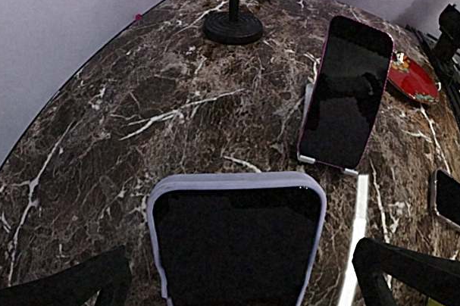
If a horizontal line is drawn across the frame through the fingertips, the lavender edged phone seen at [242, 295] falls below it.
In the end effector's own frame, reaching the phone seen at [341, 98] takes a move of 10.4 cm to the right, 5.4 cm up and 13.8 cm forward.
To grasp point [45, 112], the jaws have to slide left.
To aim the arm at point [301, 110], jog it 9.1 cm to the right and 3.1 cm up.
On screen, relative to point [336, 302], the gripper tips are higher.
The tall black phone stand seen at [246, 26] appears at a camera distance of 36.1 cm.
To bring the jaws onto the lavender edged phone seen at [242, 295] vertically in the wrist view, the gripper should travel 3.8 cm down.
